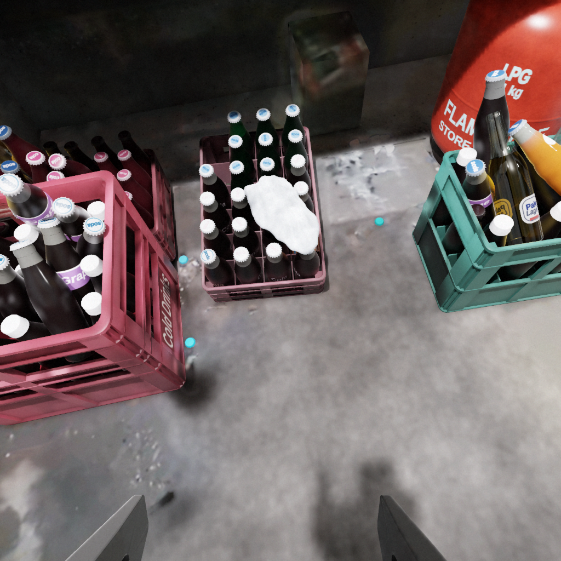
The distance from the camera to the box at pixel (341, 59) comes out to 928 mm.
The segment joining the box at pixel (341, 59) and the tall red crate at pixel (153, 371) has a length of 839 mm.
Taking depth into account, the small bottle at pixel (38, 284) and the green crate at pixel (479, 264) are 703 mm apart.
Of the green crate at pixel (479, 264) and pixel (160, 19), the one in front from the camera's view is the green crate at pixel (479, 264).
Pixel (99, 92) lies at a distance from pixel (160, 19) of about 298 mm.
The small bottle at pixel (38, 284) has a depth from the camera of 541 mm.
